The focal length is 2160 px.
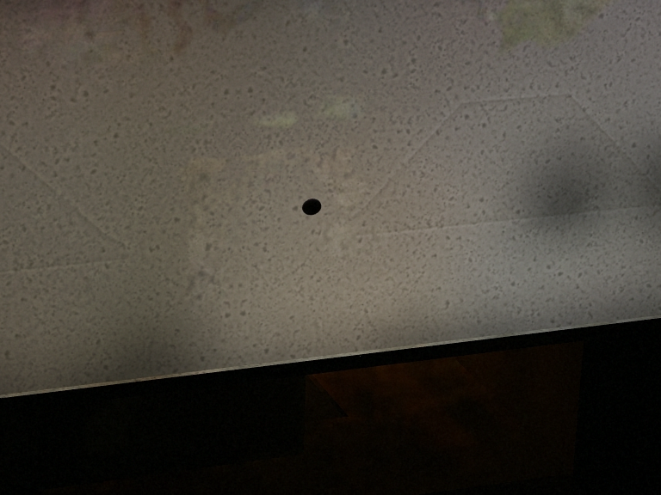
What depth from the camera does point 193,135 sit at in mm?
2854

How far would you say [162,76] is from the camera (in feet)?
9.220

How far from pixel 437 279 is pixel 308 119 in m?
0.324

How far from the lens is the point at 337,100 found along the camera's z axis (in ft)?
9.550

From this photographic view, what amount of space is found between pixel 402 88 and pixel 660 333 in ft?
1.969

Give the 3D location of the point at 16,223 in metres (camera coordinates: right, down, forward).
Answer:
(-0.408, -0.031, 2.810)

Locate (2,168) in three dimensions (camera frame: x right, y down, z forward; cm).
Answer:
(-42.2, -10.1, 277.7)

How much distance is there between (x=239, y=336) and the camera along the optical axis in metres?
2.982

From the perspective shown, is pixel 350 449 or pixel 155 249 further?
pixel 350 449

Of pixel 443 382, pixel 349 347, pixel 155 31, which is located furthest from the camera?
pixel 443 382

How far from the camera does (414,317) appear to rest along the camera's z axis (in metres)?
3.070

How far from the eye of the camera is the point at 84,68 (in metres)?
2.770

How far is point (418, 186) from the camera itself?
2.999 m

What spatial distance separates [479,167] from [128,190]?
507 millimetres

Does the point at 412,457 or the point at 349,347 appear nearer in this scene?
the point at 349,347

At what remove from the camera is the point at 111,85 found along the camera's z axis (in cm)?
279.0

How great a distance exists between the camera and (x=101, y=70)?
2.778 m

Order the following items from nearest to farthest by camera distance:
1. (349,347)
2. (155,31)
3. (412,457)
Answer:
(155,31), (349,347), (412,457)

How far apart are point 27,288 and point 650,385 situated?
3.224 ft

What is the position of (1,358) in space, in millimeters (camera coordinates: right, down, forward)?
(-437, 148, 2869)

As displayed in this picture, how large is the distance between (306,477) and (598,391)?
0.454 metres

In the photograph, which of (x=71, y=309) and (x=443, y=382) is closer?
(x=71, y=309)

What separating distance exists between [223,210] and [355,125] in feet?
0.702
